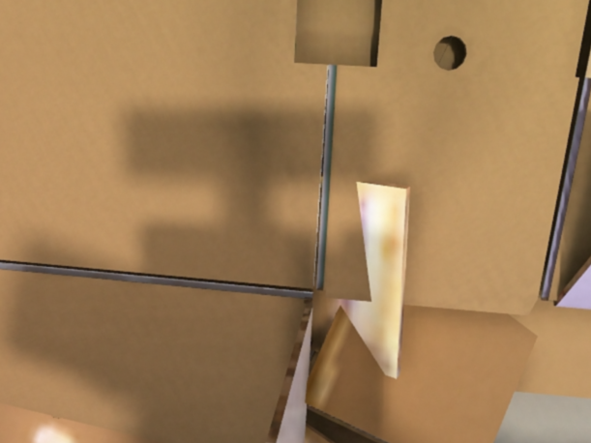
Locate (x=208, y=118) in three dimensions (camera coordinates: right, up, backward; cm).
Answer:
(-3.4, 4.0, -19.9)

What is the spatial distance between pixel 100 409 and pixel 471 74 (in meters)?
0.222

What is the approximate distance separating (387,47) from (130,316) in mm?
156

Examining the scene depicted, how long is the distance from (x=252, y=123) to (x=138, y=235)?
0.068m

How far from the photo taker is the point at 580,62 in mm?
189

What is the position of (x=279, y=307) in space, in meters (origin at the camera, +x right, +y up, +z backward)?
(-0.007, -0.036, -0.217)

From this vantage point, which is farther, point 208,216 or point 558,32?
point 208,216

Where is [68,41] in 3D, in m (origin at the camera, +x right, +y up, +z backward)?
(-0.087, 0.069, -0.198)

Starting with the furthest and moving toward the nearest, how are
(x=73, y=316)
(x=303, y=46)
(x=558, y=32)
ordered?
1. (x=73, y=316)
2. (x=303, y=46)
3. (x=558, y=32)

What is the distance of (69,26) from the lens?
0.196 m

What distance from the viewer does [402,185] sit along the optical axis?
0.647ft

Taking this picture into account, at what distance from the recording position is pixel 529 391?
22.3 cm

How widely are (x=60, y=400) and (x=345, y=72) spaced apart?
20.2 cm

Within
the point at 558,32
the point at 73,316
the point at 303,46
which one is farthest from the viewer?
the point at 73,316

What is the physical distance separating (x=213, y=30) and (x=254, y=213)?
0.071m

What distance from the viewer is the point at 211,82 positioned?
0.195 meters

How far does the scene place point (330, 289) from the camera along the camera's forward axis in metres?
0.212

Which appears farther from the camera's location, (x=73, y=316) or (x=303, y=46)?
(x=73, y=316)

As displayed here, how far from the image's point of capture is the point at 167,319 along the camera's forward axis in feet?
0.743

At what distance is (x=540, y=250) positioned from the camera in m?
0.198

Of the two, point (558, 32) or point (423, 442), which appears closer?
point (558, 32)

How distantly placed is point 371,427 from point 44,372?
0.154m

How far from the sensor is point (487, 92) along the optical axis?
0.606 ft
